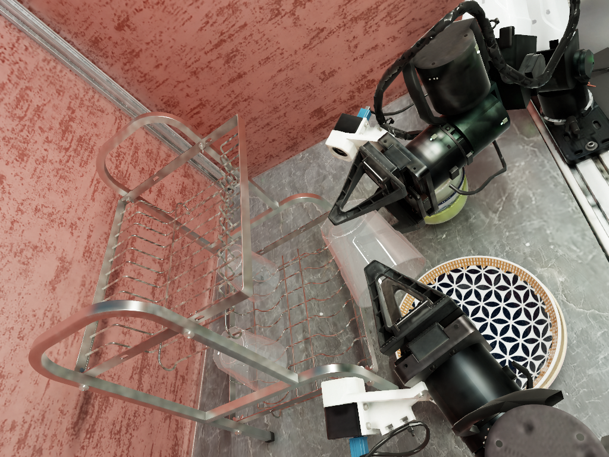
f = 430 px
How far away does pixel (179, 198) sit from the point where this was shot?
a: 712 millimetres b: 1046 millimetres c: 2257 millimetres d: 1537 millimetres
Answer: b: 1046 millimetres
The yellow green bowl at (437, 218): more than 410 millimetres from the lens or not?
a: No b: Yes
Answer: b: Yes
Range to pixel (492, 160)?
a: 714 millimetres b: 1328 millimetres
Answer: a: 714 millimetres
Is pixel (63, 224) nearer the camera than the silver dish rack at (213, 338) is?
a: No b: Yes
Answer: a: No
whats closer to the camera pixel (564, 328) or pixel (416, 235)
a: pixel (416, 235) b: pixel (564, 328)
Answer: b: pixel (564, 328)
What is the distance between the camera and pixel (156, 52)?
a: 531 millimetres b: 920 millimetres c: 1591 millimetres
Answer: b: 920 millimetres
